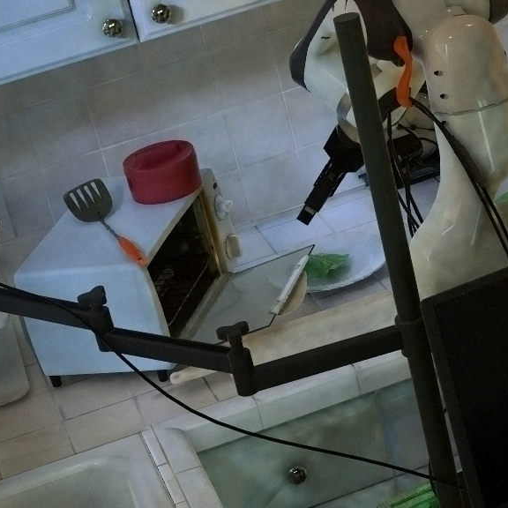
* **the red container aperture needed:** 0.12 m
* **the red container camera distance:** 2.88 m
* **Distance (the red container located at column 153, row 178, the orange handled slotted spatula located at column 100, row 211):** 0.10 m
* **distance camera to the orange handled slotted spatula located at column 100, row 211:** 2.90 m
